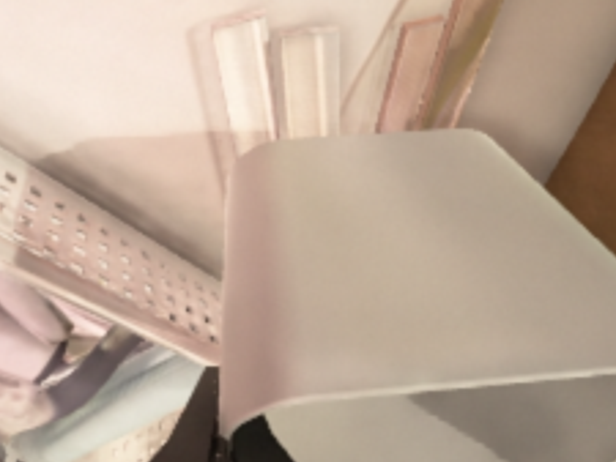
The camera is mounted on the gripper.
State how much farther from the camera the point at (124, 400) is than the empty white container near (442, 285). Report lengths in cm. 13.6
Is the point at (439, 28) set back farther from the camera than the point at (598, 124)? (Y/N) N
What distance separates the point at (598, 124) from the empty white container near (442, 285), in cm? 14.6
depth of the point at (239, 362)
Report lengths in cm. 9.6
